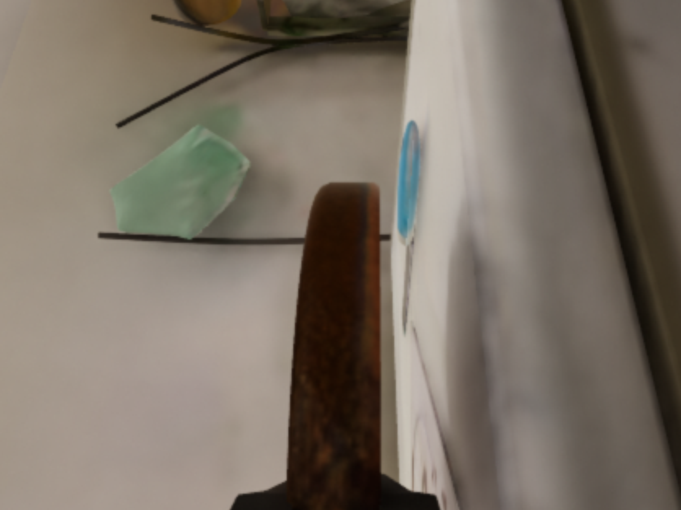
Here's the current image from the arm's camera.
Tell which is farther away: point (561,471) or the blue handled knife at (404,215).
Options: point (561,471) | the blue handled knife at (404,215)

the blue handled knife at (404,215)

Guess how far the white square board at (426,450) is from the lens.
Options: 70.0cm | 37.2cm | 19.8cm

37.2cm

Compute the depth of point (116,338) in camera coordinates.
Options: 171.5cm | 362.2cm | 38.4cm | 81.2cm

81.2cm

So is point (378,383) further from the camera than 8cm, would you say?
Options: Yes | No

Yes

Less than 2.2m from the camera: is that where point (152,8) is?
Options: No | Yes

Yes

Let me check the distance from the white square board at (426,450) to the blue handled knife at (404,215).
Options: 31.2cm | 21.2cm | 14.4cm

14.4cm

